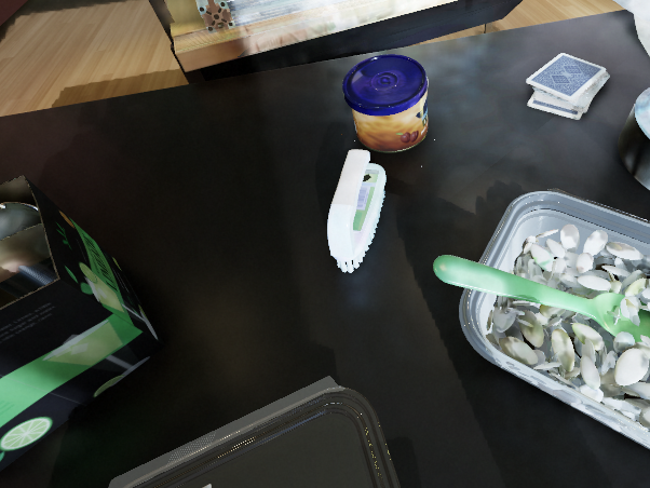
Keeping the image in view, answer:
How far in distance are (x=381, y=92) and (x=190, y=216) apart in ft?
0.741

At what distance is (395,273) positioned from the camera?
32.6cm

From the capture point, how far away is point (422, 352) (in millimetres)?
287

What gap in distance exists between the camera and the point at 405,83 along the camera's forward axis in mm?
362

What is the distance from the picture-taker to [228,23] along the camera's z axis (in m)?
0.543

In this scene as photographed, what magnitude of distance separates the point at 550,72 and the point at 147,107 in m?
0.526

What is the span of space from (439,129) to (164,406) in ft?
1.153

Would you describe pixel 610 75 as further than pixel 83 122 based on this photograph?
No

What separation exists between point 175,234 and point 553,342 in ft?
1.111

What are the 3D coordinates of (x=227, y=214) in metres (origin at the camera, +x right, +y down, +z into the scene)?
(-0.089, -0.034, 0.406)

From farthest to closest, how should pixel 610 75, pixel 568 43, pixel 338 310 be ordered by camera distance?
pixel 568 43 → pixel 610 75 → pixel 338 310

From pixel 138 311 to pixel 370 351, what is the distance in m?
0.179

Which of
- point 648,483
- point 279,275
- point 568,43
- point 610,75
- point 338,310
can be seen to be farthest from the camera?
point 568,43

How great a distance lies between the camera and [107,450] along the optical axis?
0.310 m

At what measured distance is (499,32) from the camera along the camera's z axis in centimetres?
50.4

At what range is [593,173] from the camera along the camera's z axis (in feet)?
1.087

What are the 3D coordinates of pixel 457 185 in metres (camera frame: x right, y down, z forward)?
(0.136, -0.060, 0.362)

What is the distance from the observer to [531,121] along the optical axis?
1.273ft

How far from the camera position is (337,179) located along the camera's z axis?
1.316 feet

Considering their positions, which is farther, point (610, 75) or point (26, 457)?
point (610, 75)

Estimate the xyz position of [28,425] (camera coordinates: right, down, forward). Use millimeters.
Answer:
(-176, 107, 310)

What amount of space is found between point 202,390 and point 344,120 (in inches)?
12.03

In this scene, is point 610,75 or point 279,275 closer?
point 279,275
